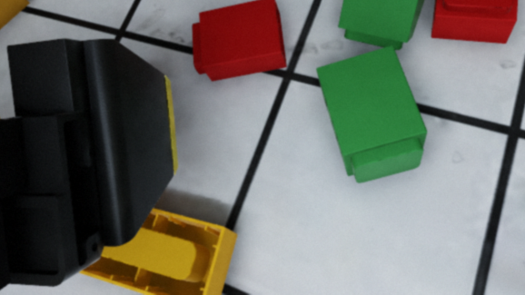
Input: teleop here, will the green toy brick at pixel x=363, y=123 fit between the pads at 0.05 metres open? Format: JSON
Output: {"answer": true}
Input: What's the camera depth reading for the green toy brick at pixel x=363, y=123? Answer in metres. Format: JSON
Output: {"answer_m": 0.185}
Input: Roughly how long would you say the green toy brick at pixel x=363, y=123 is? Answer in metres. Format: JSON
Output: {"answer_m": 0.050}
